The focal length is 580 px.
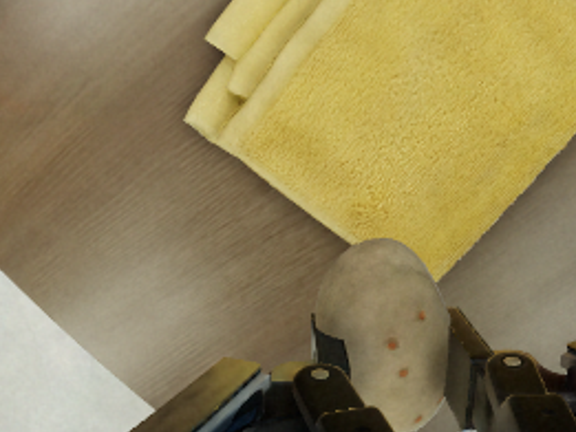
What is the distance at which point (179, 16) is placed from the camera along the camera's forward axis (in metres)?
0.283

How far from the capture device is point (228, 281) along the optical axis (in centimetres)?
35.5

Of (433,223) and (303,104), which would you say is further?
(433,223)

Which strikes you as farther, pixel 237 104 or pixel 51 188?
pixel 51 188

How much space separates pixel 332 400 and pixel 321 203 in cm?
20.9

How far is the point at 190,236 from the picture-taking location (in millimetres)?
342

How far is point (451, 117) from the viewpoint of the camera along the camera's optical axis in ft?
0.919

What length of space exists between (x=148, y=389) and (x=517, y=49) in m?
0.330

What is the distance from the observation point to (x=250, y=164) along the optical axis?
0.311 metres

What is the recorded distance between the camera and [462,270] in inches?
13.54

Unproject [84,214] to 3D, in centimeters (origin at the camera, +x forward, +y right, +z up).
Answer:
(33.9, -12.4, 0.1)

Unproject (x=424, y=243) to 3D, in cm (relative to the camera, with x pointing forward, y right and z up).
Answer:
(31.4, 7.6, -1.5)

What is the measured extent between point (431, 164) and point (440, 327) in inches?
6.31

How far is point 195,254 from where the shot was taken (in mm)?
347

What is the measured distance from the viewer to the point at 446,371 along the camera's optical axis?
15.3 centimetres

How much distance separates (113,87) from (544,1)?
227mm

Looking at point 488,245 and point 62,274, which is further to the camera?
point 62,274
